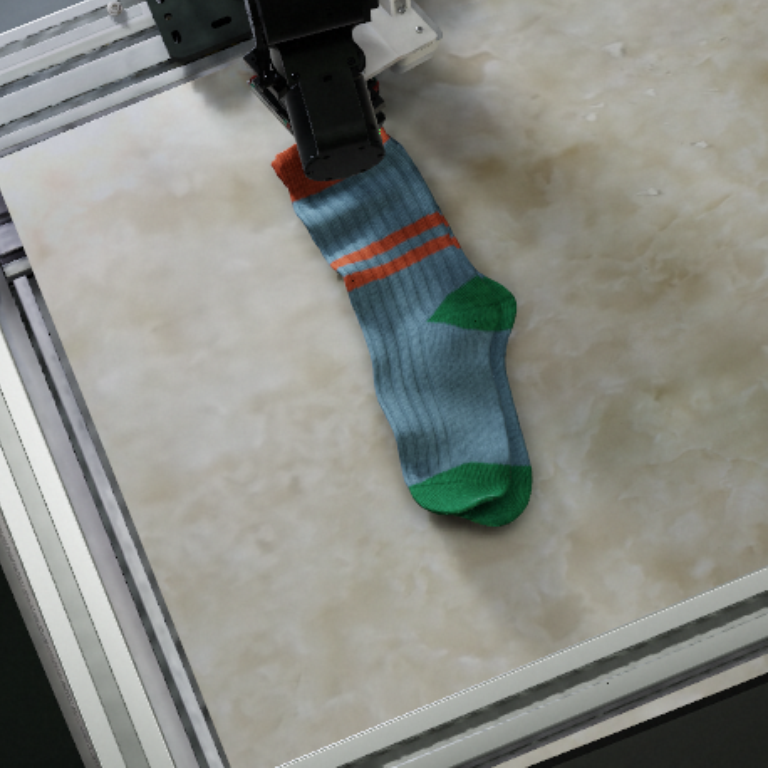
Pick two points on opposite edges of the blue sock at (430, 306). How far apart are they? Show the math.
Physical span: about 9.5 cm
Edge pixels: (364, 334), (486, 284)
Span in the image = sqrt((486 - 364)^2 + (334 - 284)^2) = 132 px
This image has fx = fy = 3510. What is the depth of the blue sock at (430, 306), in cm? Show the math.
Depth = focal length * physical span / span in the image = 3510 * 9.5 / 132 = 252.6 cm
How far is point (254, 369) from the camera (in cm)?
252.9
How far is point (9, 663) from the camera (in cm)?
326.9
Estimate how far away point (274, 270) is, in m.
2.554
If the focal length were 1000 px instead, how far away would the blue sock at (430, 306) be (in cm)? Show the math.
Depth = focal length * physical span / span in the image = 1000 * 9.5 / 132 = 72.0 cm
